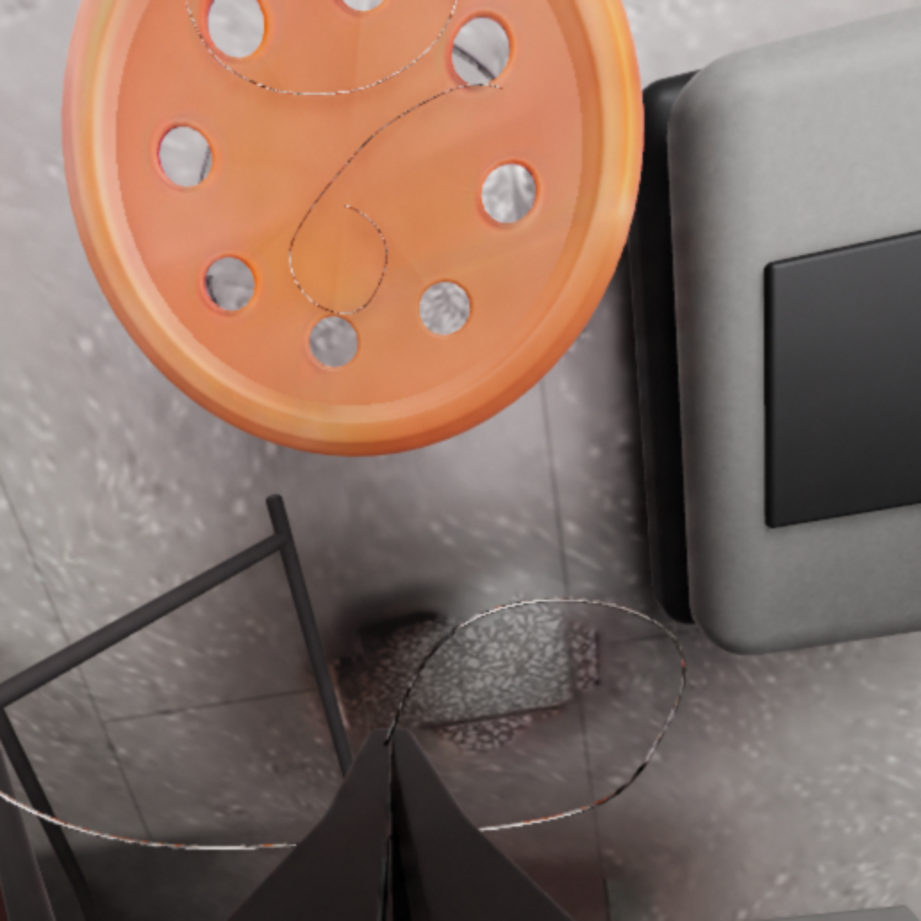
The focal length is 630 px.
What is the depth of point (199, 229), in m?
0.318
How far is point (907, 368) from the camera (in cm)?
44.9
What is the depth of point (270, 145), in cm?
30.5
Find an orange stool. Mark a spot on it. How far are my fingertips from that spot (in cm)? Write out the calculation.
Where the fingertips would meet: pixel (390, 757), depth ≈ 11.3 cm
Orange stool: pixel (256, 357), depth ≈ 33.8 cm
Ahead = object depth - fingertip depth = 33.8 - 11.3 = 22.5 cm
Right of the fingertips ≈ -6.6 cm
Down from the fingertips ≈ -12.7 cm
Distance = √(ahead² + right² + down²) = √(22.5² + (-6.6)² + (-12.7)²) = 26.7 cm
